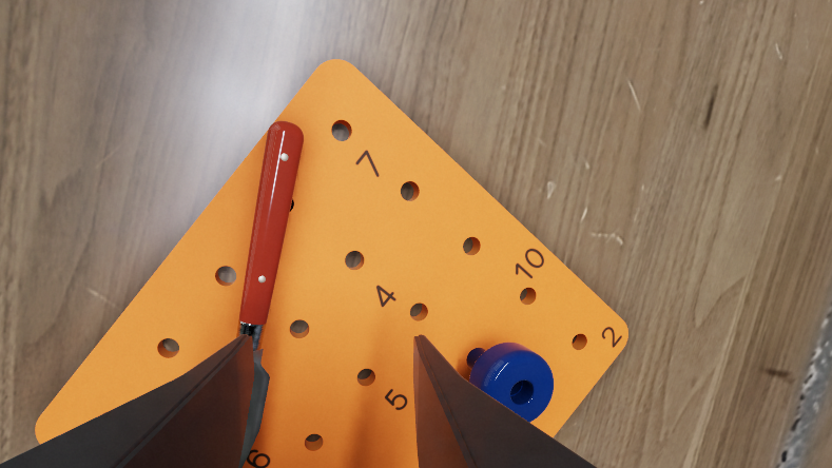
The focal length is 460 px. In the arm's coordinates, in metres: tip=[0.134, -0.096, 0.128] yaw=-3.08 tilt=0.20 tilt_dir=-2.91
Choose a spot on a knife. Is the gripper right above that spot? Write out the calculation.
Knife: at (276, 157)
Where the gripper would land: (311, 292)
Offset right in the picture: about -0.013 m
Offset up in the picture: about 0.057 m
Picture right, in the arm's axes = (cos(yaw), sin(yaw)) = (cos(-3.08), sin(-3.08)) = (-0.998, -0.062)
Picture up, in the arm's axes = (-sin(yaw), cos(yaw)) = (0.062, -0.998)
Move = offset right * picture right + offset up * picture up = -0.013 * (-0.998, -0.062) + 0.057 * (0.062, -0.998) = (0.017, -0.056) m
Target = tip + move = (0.134, -0.096) + (0.017, -0.056) = (0.151, -0.152) m
Distance to move = sqrt(0.017^2 + (-0.056)^2) = 0.059 m
Lined up (within 0.02 m)? 0.059 >= 0.02, so no
